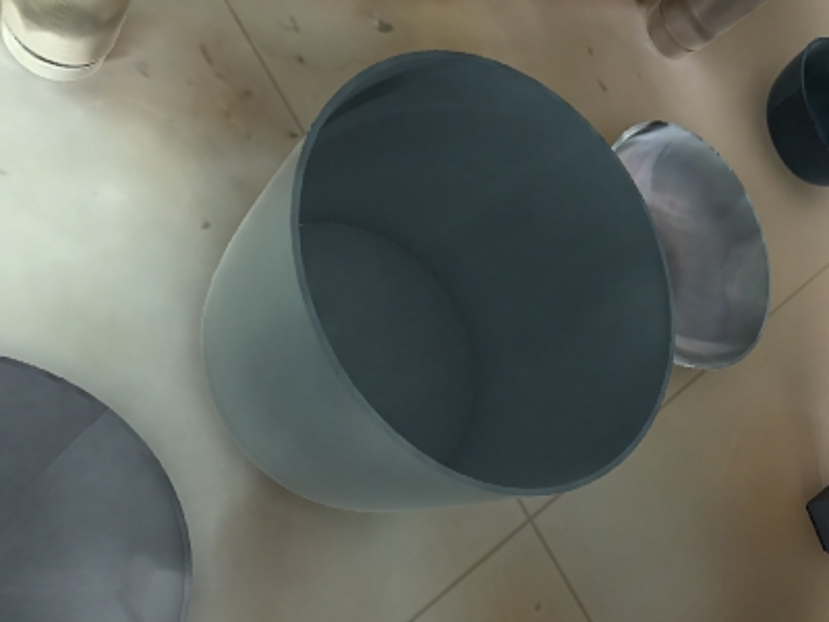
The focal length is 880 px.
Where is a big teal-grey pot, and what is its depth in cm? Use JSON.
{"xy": [369, 359], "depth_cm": 45.9}
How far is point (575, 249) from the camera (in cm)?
43.3
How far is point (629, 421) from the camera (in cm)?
38.3
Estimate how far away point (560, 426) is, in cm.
42.7
